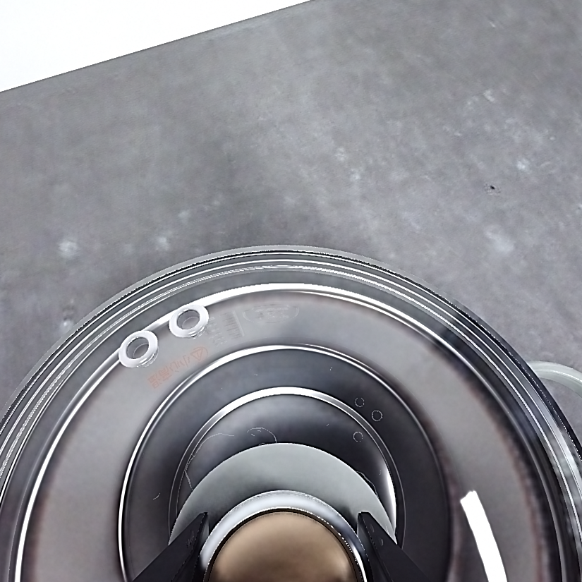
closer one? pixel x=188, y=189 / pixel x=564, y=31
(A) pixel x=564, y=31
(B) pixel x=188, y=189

B

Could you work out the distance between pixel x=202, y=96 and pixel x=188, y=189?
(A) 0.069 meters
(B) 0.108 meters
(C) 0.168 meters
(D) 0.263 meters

B

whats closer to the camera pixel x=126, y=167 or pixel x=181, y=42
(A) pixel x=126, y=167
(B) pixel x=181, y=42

A

